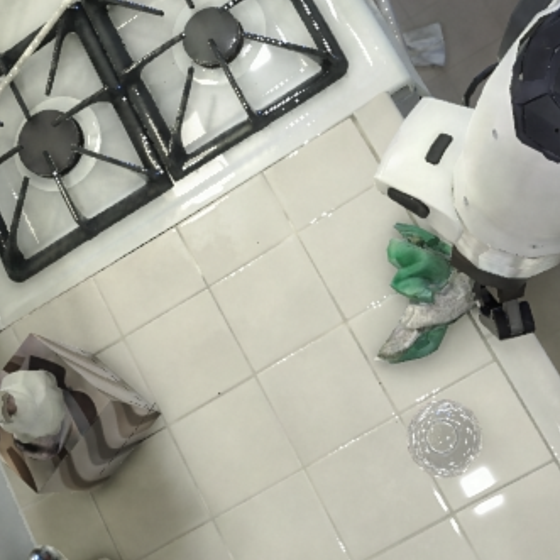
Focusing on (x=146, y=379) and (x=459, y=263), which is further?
(x=146, y=379)

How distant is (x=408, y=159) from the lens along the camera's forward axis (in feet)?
1.700

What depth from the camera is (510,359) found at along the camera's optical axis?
81.9 cm

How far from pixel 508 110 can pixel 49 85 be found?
73.0 centimetres

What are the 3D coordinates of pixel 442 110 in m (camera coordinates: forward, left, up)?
(0.524, -0.099, 0.102)

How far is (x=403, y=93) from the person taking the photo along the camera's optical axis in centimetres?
92.7

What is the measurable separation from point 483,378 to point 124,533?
411 millimetres

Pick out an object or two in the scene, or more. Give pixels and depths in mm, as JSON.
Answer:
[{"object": "stove grate", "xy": [154, 170], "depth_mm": 955}]

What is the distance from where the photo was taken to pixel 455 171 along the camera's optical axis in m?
0.487

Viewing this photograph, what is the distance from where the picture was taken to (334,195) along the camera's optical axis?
89.7 cm

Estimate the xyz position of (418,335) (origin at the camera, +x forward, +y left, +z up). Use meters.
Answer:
(0.815, -0.136, -0.057)

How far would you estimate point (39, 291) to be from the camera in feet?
3.167

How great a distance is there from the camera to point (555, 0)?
41.8 centimetres

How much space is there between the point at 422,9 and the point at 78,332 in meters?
1.296

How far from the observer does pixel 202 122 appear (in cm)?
97.9

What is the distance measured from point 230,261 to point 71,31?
0.348 m
